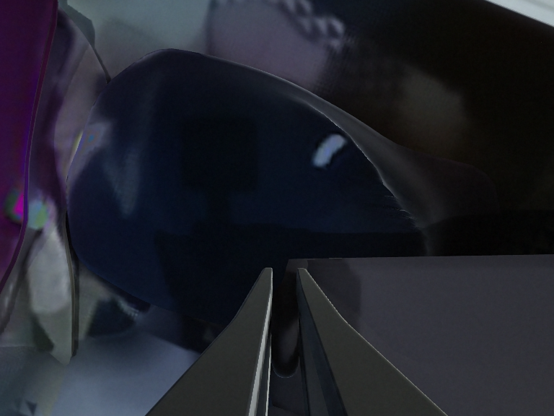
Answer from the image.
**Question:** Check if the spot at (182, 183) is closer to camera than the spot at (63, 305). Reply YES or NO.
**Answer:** YES.

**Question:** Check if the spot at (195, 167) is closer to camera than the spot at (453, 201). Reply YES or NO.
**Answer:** YES.

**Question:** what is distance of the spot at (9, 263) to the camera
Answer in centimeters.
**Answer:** About 17.4 centimetres.

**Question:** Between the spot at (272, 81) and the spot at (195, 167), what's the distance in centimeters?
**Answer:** About 9.2 centimetres.

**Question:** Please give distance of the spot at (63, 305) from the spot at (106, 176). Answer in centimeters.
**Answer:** About 13.2 centimetres.

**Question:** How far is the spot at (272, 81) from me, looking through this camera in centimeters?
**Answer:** About 18.4 centimetres.

